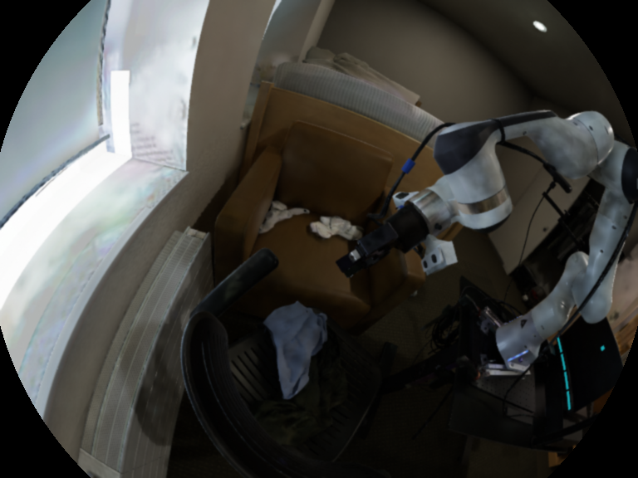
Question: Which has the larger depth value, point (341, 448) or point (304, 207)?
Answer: point (304, 207)

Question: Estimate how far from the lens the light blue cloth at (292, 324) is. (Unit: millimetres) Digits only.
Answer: 632

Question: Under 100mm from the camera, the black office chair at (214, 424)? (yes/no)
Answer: No

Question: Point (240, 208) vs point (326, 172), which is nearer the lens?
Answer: point (240, 208)

